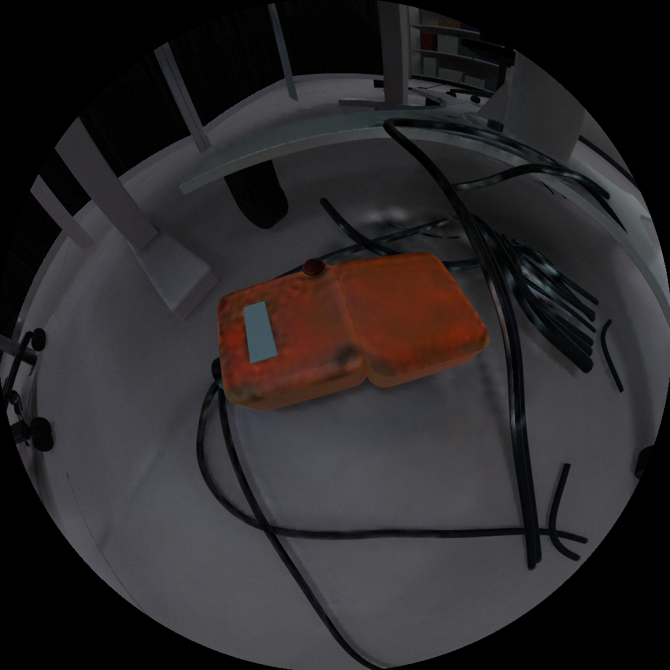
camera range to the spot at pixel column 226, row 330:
135 mm
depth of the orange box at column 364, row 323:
130 mm
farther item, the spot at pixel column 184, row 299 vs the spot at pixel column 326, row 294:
The spot at pixel column 184, row 299
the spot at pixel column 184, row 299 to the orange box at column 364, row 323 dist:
209 mm
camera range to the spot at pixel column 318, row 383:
122 mm
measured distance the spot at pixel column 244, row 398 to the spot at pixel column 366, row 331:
77 mm
